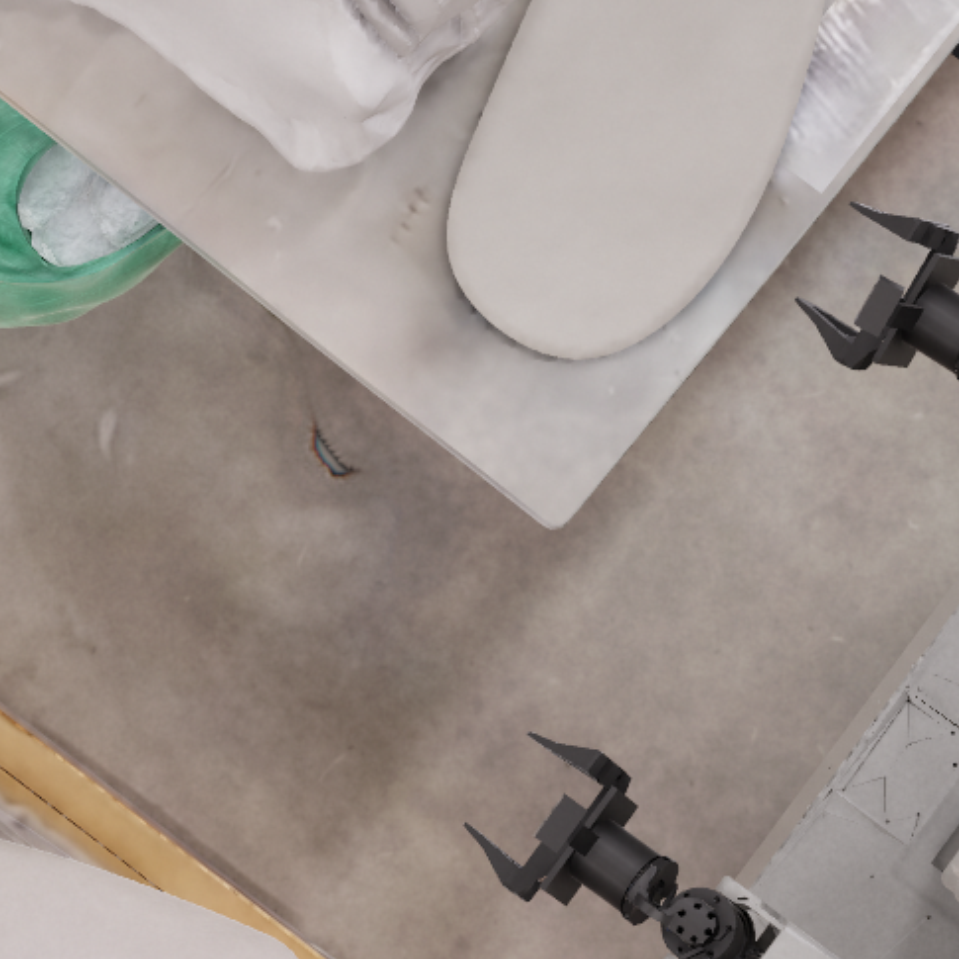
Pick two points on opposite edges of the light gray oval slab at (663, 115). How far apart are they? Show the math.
Real span ≈ 24.7 cm
Edges: (510, 48), (774, 164)
Apparent span = √((774 − 510)² + (164 − 48)²) = 288 px
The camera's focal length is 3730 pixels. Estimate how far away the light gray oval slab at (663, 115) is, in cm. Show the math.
Depth = focal length × real span ÷ apparent span = 3730 × 24.7 ÷ 288 = 319.9 cm
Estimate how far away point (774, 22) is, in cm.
319.7
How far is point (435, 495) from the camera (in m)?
3.941
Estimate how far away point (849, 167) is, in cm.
319.4
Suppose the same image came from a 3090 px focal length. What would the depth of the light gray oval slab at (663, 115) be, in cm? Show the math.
Depth = focal length × real span ÷ apparent span = 3090 × 24.7 ÷ 288 = 265.0 cm
